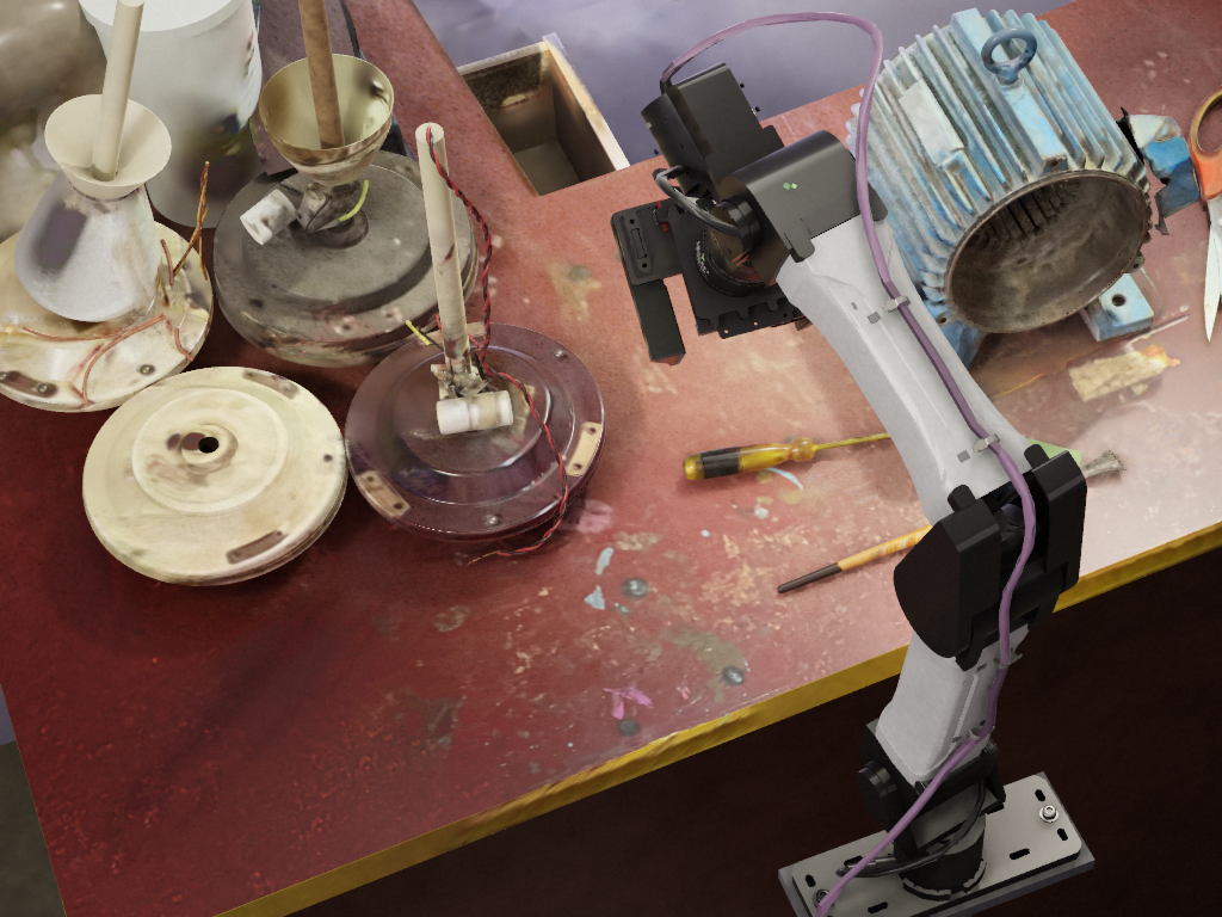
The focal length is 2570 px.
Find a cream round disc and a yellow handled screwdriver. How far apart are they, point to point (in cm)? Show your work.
Cream round disc: pixel (198, 502), depth ≈ 196.9 cm
Yellow handled screwdriver: pixel (713, 468), depth ≈ 204.2 cm
Difference across the image ≈ 39.8 cm
Depth difference = 204.2 − 196.9 = 7.3 cm
Total distance = √(difference across the image² + depth difference²) = √(39.8² + 7.3²) = 40.5 cm
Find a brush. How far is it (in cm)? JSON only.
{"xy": [884, 548], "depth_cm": 199.5}
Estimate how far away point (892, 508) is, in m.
2.031
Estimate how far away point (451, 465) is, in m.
1.988
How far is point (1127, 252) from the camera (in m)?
2.052
